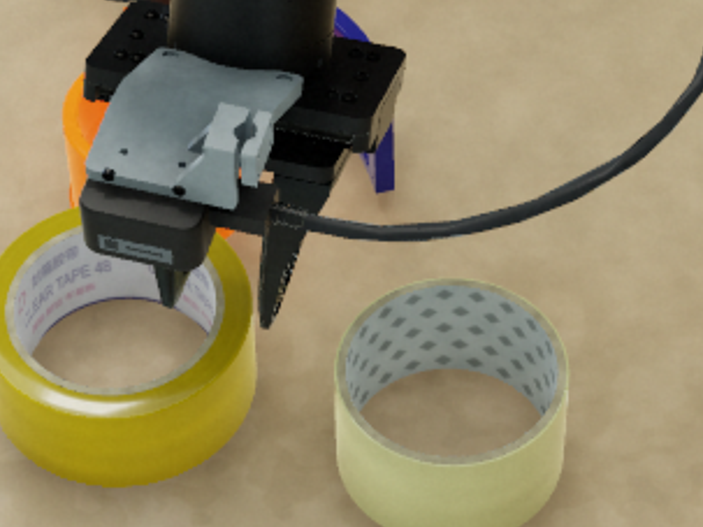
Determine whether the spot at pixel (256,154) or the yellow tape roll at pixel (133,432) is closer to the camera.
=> The spot at pixel (256,154).
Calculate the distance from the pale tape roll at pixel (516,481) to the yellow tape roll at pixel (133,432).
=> 0.140 m.
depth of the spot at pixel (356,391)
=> 1.100 m.
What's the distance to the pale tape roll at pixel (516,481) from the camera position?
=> 1.055 m.
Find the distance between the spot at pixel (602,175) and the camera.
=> 0.951 m.
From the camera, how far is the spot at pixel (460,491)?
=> 1.048 m.
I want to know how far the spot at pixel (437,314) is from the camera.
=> 1.099 m.
